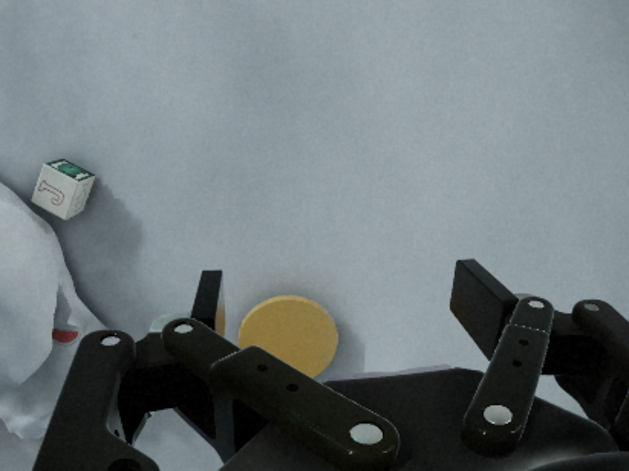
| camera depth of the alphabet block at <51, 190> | 26 cm |
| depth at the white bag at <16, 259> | 23 cm |
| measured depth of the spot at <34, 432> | 31 cm |
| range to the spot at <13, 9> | 25 cm |
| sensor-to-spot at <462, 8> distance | 28 cm |
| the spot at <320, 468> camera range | 7 cm |
